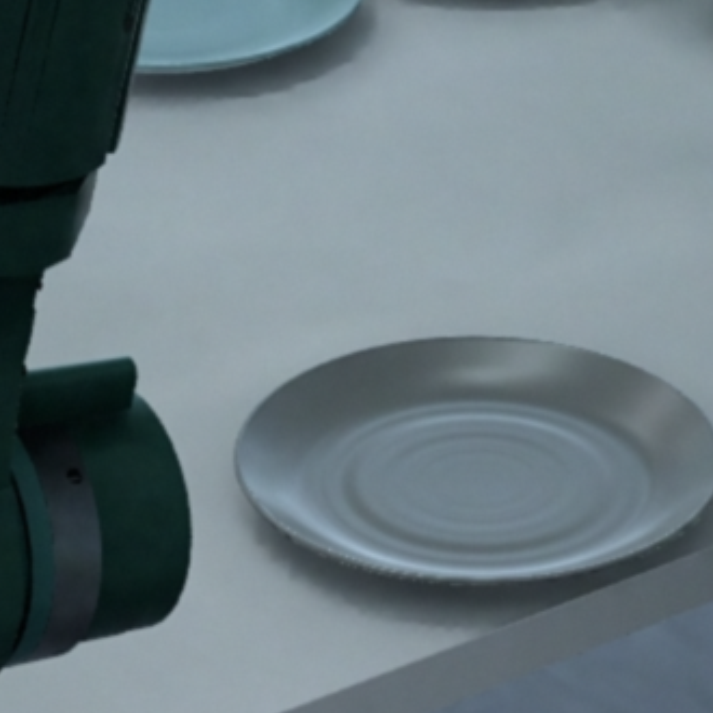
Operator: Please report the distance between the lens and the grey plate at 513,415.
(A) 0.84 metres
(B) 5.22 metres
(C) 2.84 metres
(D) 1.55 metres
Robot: D
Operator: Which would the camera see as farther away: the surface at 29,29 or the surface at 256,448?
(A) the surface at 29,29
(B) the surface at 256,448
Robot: B
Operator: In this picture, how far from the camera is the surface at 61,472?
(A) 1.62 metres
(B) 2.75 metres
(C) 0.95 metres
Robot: C
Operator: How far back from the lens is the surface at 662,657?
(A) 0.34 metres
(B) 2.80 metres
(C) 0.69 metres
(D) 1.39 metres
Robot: B
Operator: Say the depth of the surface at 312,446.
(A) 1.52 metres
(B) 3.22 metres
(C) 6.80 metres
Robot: A
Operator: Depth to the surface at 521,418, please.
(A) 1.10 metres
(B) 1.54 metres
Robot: B
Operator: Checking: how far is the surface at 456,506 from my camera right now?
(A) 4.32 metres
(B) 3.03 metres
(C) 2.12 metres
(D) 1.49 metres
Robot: D
